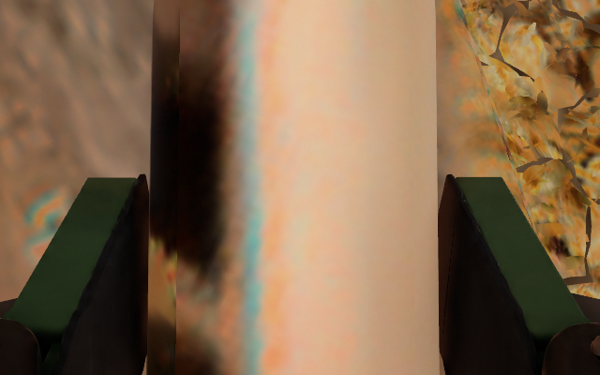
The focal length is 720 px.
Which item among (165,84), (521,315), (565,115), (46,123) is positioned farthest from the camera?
(565,115)

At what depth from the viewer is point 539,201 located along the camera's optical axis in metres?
0.28

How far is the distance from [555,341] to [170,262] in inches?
1.93

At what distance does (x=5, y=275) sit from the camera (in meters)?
0.18

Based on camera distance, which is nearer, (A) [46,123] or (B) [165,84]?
(B) [165,84]

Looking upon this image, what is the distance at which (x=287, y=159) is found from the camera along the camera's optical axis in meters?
0.09

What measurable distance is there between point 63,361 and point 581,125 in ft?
0.94

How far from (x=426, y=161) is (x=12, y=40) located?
4.98 inches

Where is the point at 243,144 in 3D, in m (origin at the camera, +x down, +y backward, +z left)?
(-0.005, -0.089, 0.007)

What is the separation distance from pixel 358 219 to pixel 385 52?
0.072 feet

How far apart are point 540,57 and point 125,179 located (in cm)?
24.7

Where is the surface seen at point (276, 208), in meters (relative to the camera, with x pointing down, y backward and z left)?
(0.003, -0.088, 0.003)

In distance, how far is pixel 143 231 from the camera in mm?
104

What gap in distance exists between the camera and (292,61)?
0.09m

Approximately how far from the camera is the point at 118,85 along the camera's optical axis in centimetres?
18.0

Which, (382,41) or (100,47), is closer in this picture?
(382,41)

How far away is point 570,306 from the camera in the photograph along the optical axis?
77 mm

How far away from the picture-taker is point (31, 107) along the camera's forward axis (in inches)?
7.07

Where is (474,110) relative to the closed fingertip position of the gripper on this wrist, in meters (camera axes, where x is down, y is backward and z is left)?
(-0.027, -0.064, -0.044)

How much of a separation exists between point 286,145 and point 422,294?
0.03 m

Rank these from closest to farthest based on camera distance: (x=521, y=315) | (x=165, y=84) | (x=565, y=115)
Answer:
(x=521, y=315) → (x=165, y=84) → (x=565, y=115)

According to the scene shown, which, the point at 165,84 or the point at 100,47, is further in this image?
the point at 100,47

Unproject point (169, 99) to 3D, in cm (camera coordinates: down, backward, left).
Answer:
(-1.2, -9.6, 1.7)

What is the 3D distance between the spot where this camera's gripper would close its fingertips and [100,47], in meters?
0.09

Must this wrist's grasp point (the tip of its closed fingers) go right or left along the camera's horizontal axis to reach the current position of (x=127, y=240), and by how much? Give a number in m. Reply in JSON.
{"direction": "left", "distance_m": 0.022}

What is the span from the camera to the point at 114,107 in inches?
7.05

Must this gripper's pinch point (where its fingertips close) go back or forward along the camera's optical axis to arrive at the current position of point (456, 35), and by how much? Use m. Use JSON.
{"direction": "forward", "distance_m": 0.066}
